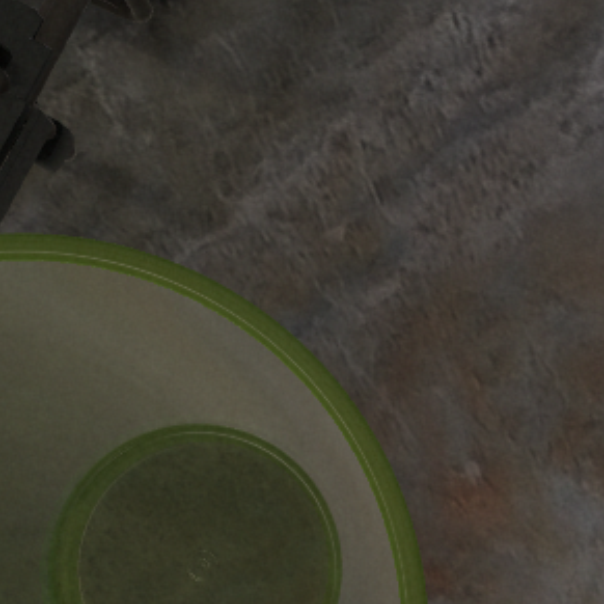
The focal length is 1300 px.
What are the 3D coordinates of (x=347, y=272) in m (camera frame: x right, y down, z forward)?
(0.010, -0.006, 0.276)

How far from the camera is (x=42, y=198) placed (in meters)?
0.282

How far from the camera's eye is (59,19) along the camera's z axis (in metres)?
0.201

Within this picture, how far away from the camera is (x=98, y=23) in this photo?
28.7cm

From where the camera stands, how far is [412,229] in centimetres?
27.6

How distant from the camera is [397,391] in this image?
0.890 ft

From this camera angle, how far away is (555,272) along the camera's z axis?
10.75 inches

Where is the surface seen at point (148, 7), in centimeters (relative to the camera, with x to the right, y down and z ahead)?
(-2.6, -5.1, 23.8)

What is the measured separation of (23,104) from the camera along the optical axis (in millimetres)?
199

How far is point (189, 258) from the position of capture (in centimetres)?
27.8

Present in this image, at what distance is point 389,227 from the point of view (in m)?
0.277

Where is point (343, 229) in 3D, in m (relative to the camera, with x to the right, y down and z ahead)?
(0.009, -0.015, 0.277)
